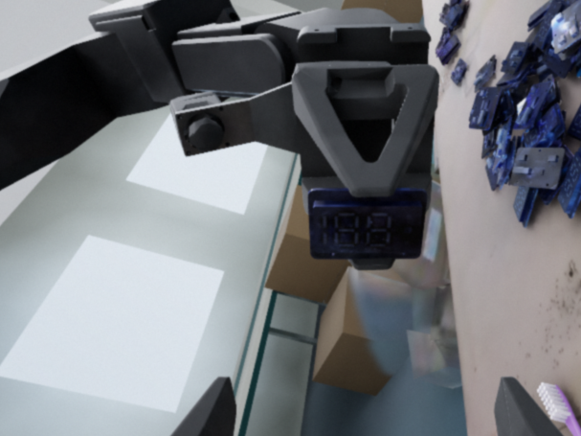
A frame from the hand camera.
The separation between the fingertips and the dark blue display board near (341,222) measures 6.9 centimeters.
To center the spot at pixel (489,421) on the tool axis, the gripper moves 10.1 centimeters to the right and 25.2 centimeters down.
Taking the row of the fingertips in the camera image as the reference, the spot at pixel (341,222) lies above it.
